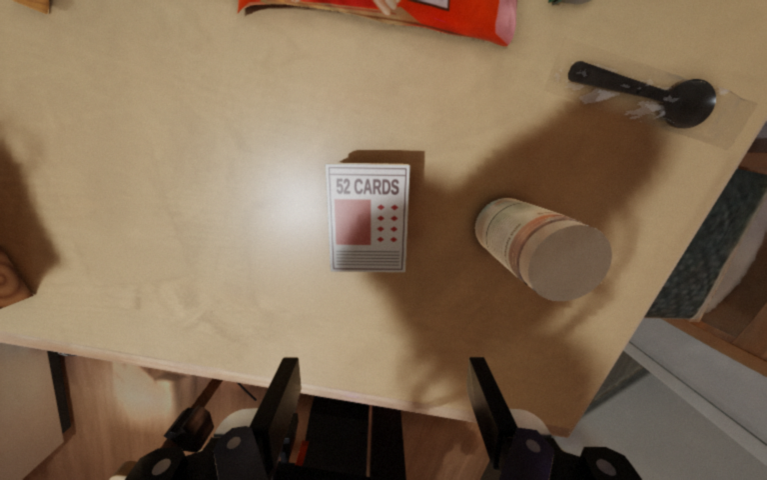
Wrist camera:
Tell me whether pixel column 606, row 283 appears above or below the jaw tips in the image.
Above.

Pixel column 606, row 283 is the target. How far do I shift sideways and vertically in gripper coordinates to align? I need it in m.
0.251 metres to the right, 0.033 metres down.

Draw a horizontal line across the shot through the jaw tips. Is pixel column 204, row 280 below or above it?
Above.

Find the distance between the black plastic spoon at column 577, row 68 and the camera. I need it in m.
Approx. 0.227 metres.

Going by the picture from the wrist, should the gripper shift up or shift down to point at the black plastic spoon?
Up.

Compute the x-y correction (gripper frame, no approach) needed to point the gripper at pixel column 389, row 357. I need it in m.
0.008 metres to the right, 0.133 metres down.

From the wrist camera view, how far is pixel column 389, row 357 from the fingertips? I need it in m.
Approx. 0.199 metres.

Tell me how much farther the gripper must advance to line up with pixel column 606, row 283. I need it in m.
Approx. 0.150 metres.

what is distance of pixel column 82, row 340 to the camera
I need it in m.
Approx. 0.312 metres.

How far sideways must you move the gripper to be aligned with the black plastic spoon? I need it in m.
0.167 metres to the right.

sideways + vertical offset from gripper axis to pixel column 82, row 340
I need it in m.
0.356 metres to the left, 0.104 metres down.

